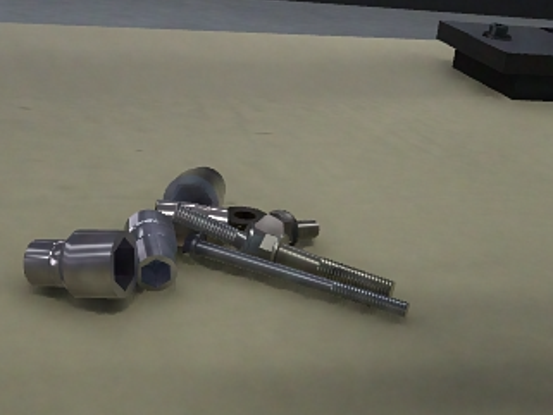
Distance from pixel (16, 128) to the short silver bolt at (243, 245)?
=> 136 millimeters.
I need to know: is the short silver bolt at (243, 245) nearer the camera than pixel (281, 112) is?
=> Yep.
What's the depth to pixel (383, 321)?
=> 291 millimeters.
